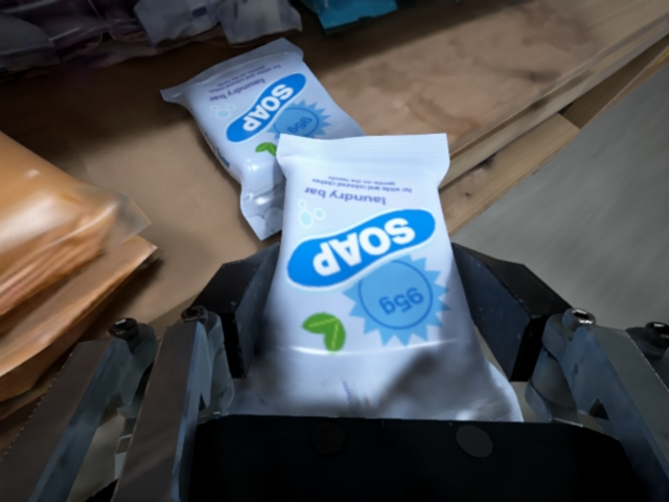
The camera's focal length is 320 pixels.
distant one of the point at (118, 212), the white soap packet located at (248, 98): The white soap packet located at (248, 98).
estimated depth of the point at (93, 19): 20.4 cm.
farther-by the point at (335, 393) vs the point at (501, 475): 5.1 cm.
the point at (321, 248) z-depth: 11.2 cm.
